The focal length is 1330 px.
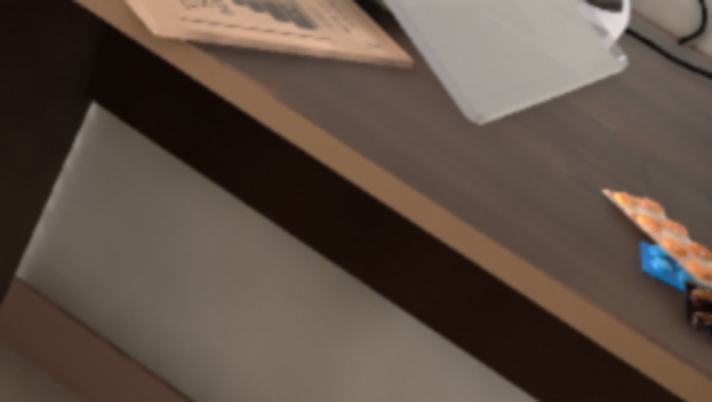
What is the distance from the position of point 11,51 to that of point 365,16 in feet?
1.523

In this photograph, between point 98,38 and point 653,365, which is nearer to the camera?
point 653,365

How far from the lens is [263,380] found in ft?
5.080

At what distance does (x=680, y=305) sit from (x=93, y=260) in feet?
3.126

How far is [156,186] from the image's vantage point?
1519mm

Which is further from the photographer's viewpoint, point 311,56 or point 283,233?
point 283,233

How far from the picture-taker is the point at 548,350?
1.355m

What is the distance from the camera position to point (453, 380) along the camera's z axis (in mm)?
1462

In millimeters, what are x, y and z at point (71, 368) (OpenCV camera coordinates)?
(-347, 204, 1630)

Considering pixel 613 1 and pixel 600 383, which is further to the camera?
pixel 600 383

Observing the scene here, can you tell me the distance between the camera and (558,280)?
2.363 ft

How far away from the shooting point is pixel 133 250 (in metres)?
1.557

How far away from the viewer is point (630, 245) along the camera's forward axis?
806 millimetres

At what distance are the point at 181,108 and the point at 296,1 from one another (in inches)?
22.62

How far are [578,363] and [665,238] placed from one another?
557 mm

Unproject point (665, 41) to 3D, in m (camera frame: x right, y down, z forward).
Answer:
(0.290, -0.150, 1.246)

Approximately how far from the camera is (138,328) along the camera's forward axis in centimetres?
158.8
